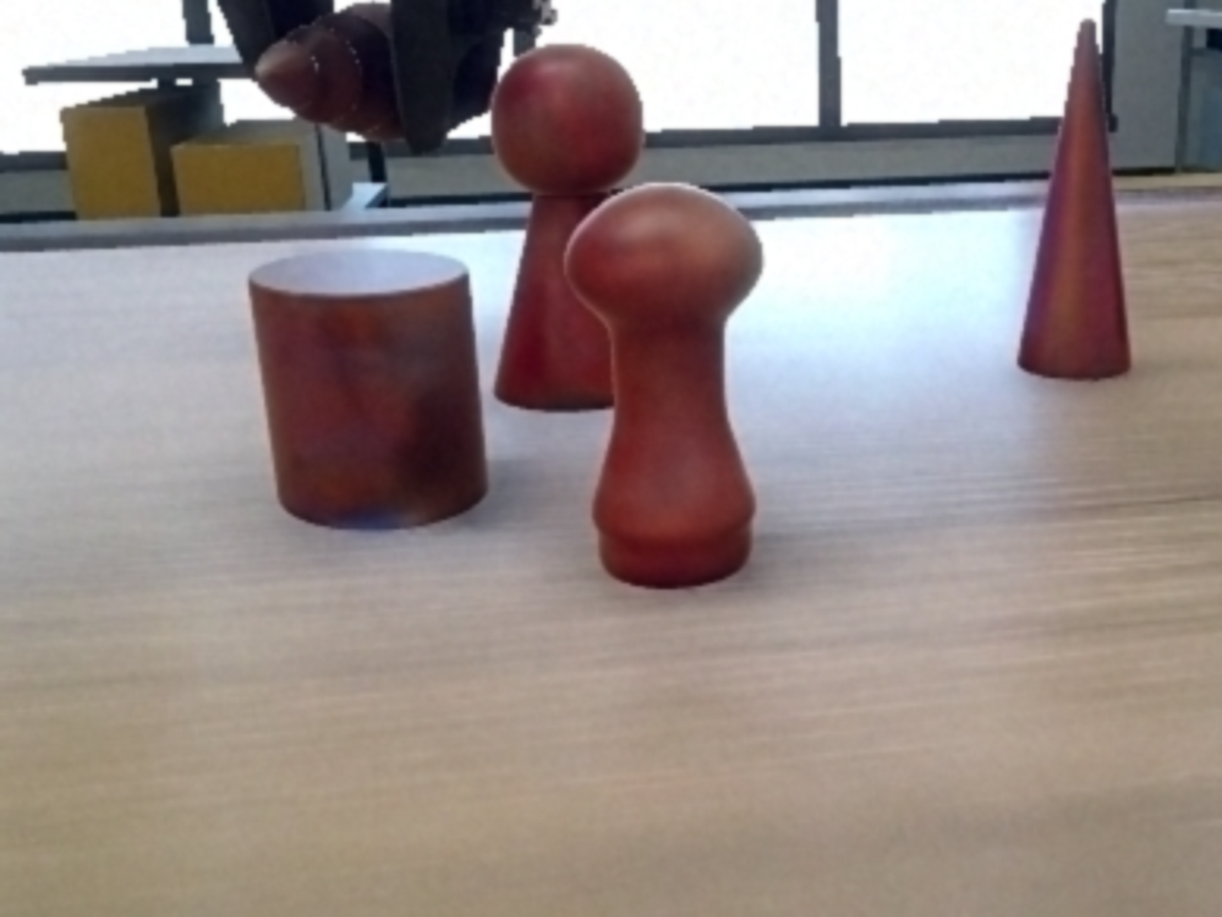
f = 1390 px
which one closer to camera, the cylinder near column 398, row 417 or the cone near column 1075, row 285?
A. the cone
B. the cylinder
Answer: B
The cylinder near column 398, row 417 — how wide is it in reality?
A. 3.5 cm
B. 1.1 cm
C. 2.0 cm
D. 0.6 cm
Answer: A
